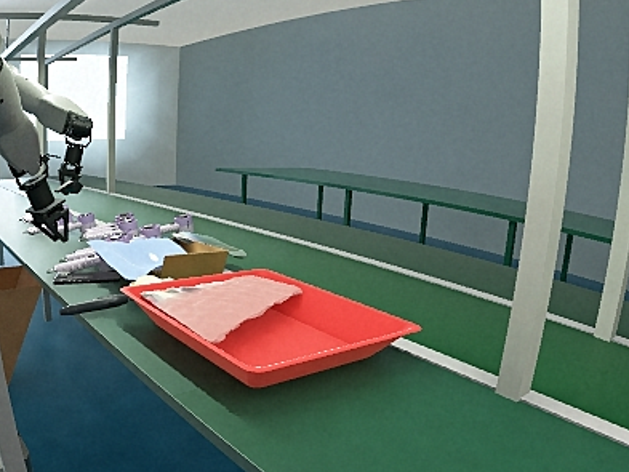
What's farther from the viewpoint: the pale blue sheet located at column 143, row 253 or the red crate located at column 244, row 316? Answer: the pale blue sheet
What's farther from the viewpoint: the surface at column 613, row 392 or the surface at column 122, row 333? Answer: the surface at column 122, row 333
What's farther from the viewpoint: the surface at column 274, row 279 or the surface at column 543, row 127? Answer: the surface at column 274, row 279
What's farther from the viewpoint: the surface at column 56, row 388 or the surface at column 111, row 269? Answer: the surface at column 56, row 388
The surface at column 271, row 218 — depth in millimetres? Answer: 2318mm
Estimate how far the surface at column 274, row 279 lies from the red crate located at column 244, row 316 in the physical scene. [millimetres] Answer: 257mm
